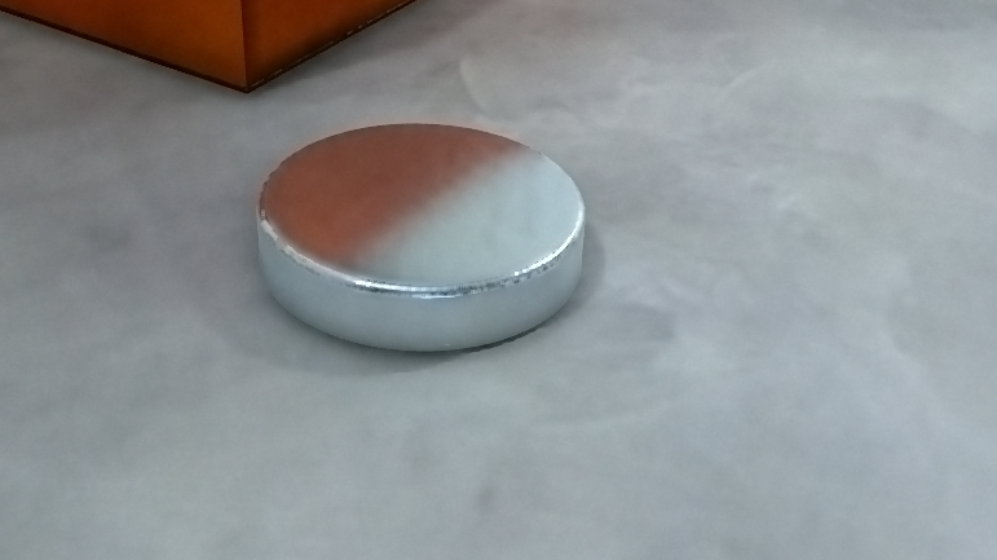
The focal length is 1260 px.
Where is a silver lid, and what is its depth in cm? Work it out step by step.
Position in the image: (446, 223)
Endpoints: (258, 236), (584, 236)
Size in pixels = 584 - 258 = 326 px
Actual size ≈ 6.0 cm
Distance = focal length × actual size / size in pixels = 1260 × 6.0 / 326 = 23.2 cm
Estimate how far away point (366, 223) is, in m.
0.23
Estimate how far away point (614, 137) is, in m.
0.30
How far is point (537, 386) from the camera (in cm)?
22.2
